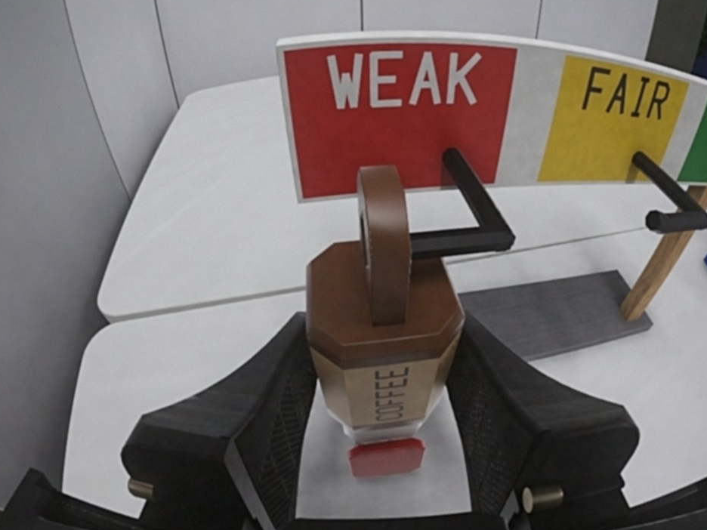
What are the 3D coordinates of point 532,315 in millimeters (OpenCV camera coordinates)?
(118, 34, 229)

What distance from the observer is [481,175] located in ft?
0.407

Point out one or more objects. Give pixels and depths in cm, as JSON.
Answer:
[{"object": "board", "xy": [538, 129], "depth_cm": 11.2}, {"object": "coffee container", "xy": [387, 344], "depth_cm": 8.5}]

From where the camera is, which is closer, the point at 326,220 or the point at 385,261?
the point at 385,261

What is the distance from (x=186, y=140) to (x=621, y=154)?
514mm

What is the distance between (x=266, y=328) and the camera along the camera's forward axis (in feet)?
0.807

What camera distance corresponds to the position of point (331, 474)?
0.575ft

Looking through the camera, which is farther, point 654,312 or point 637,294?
point 654,312

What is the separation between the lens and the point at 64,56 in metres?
0.272

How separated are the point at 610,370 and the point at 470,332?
0.181 metres

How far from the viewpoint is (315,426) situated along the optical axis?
0.641 feet

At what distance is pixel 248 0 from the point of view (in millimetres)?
594

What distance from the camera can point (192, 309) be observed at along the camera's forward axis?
0.880 ft

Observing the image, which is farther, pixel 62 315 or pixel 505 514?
pixel 62 315

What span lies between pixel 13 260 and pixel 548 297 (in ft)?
1.322

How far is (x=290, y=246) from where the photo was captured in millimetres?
303

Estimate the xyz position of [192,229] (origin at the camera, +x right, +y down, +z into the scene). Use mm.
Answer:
(-150, -33, 329)

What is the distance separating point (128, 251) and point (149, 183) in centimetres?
12.6
